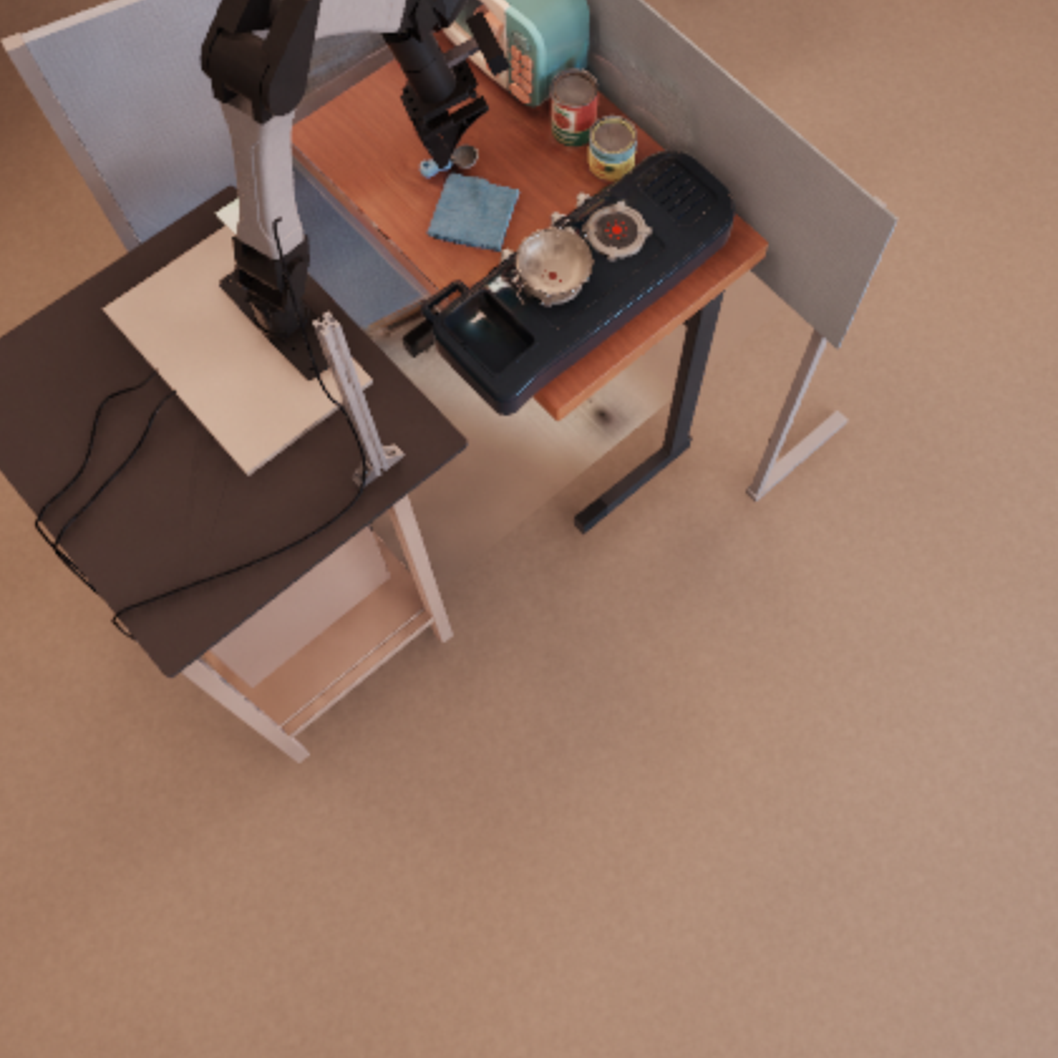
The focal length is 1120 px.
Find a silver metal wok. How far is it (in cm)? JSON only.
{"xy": [570, 260], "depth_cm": 148.1}
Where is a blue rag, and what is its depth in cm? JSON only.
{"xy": [467, 225], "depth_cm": 154.5}
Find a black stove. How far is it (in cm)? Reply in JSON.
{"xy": [500, 348], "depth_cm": 147.5}
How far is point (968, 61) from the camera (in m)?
2.59
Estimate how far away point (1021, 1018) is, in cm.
189.7
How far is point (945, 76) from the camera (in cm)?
257.7
